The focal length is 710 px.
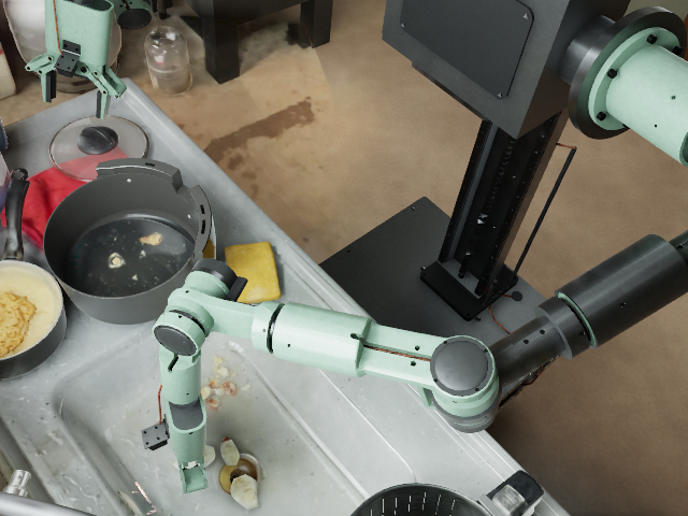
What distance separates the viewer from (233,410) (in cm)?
112.5

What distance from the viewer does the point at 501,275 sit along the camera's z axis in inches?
68.90

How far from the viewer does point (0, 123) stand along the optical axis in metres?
1.15

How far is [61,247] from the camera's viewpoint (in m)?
1.11

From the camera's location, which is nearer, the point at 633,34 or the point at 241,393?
the point at 633,34

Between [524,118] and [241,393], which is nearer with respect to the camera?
[524,118]

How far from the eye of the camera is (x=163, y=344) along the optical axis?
777 millimetres

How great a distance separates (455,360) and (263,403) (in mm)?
523

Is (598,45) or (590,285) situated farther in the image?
(598,45)

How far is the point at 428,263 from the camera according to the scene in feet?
5.81

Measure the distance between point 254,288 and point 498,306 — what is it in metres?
0.79

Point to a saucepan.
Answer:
(11, 263)

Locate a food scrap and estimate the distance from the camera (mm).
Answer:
(247, 496), 1039 mm

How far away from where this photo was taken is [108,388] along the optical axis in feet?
3.51

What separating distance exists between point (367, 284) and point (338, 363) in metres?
1.01

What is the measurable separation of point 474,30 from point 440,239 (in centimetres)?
94.4

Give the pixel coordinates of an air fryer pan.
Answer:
(134, 186)

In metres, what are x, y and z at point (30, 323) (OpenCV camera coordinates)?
(-0.454, 0.094, 1.024)

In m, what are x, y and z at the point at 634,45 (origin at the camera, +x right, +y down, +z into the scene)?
(0.331, -0.241, 0.804)

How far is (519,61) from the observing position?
0.89 metres
